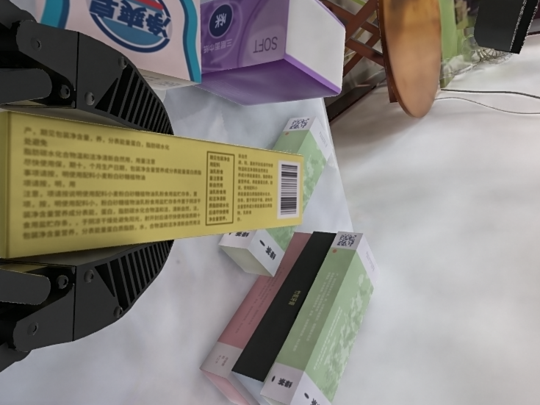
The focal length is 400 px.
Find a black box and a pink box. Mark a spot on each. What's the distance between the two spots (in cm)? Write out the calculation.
Black box: at (252, 370), depth ≈ 36.0 cm
Pink box: at (218, 362), depth ≈ 38.0 cm
Difference in the image plane ≈ 3.5 cm
Depth difference = 38.0 − 36.0 = 2.0 cm
Straight-line distance = √(difference in the image plane² + depth difference²) = √(3.5² + 2.0²) = 4.0 cm
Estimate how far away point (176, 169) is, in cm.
16.2
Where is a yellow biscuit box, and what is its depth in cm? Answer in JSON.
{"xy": [79, 183], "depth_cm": 13.0}
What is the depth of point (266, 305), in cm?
41.6
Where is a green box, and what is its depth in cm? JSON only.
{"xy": [308, 366], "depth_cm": 34.9}
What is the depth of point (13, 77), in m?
0.09
